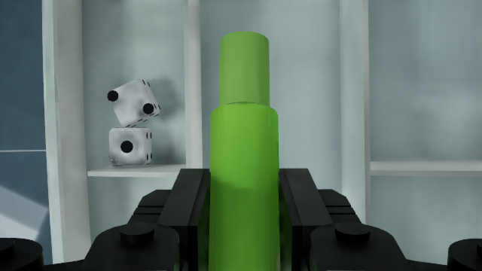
| object width the white die at [131, 144] | 15 millimeters |
| the die at [128, 97] real width | 15 millimeters |
| the green tube-the white die at [131, 144] closer to camera | The green tube |
